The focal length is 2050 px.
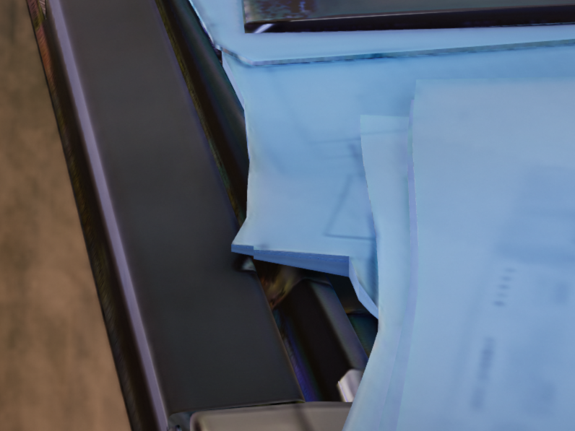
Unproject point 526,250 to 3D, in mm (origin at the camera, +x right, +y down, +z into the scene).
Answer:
(86, 12, 730)

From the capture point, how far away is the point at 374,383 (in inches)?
25.93

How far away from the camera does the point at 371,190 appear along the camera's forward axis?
0.785 meters

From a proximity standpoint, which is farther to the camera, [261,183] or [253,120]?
[253,120]

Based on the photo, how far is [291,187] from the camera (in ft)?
2.600

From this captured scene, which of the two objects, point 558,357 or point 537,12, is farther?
point 537,12

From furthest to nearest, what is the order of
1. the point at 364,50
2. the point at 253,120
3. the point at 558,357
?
1. the point at 364,50
2. the point at 253,120
3. the point at 558,357

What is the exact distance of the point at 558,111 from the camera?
0.840 m

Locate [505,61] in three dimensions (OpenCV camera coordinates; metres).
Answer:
(0.097, -0.069, 0.908)

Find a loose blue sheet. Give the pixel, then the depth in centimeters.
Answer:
(378, 69), 89.9 centimeters

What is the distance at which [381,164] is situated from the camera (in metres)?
0.806

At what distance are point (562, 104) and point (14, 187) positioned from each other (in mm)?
238

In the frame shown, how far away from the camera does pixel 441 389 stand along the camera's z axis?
0.646 meters

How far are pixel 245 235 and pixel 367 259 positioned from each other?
4.8 centimetres

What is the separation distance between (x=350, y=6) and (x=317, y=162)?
0.165m

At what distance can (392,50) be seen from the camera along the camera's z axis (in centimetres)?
91.3

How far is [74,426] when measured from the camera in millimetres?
695

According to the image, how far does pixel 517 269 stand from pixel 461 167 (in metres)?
0.085
